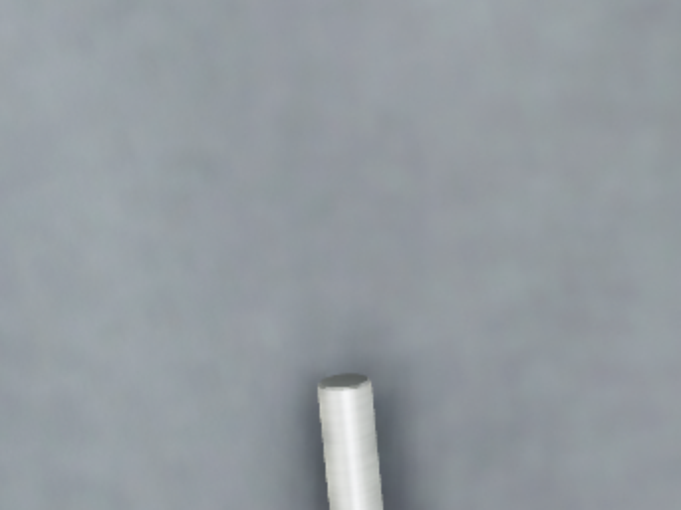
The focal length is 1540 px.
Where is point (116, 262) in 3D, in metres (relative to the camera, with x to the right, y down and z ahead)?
(-0.026, 0.001, 0.175)

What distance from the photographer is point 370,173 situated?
0.172 meters

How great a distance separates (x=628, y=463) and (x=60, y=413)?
66mm

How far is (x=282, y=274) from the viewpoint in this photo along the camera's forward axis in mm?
175

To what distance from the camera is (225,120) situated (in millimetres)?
172

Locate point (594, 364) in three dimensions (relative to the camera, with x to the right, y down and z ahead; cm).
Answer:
(2.9, 1.2, 17.6)

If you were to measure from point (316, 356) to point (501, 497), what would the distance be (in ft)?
0.089

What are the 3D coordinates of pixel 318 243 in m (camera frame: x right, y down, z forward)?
(-0.002, -0.001, 0.174)

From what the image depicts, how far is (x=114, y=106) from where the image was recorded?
0.563ft

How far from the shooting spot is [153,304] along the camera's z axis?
176 millimetres

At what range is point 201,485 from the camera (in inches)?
7.10

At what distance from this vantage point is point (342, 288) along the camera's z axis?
0.574 ft

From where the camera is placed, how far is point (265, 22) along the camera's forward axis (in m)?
0.169

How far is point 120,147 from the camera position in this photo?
0.566 ft
